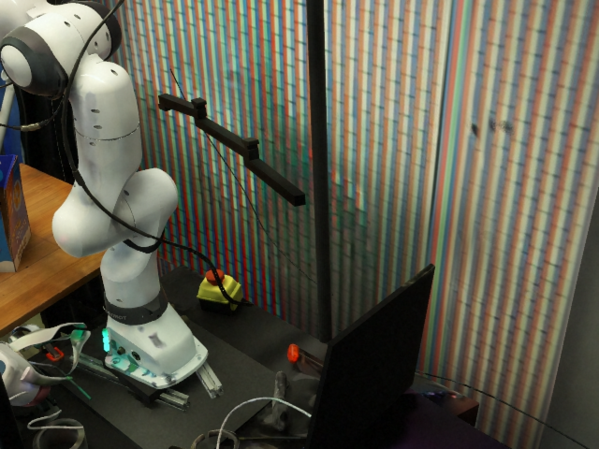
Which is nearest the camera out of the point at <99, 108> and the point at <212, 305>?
point at <99, 108>
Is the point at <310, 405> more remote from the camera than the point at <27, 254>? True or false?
False
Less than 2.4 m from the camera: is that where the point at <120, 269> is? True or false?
True
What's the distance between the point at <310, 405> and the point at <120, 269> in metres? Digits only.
0.47
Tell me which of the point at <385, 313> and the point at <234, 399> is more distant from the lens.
point at <234, 399>
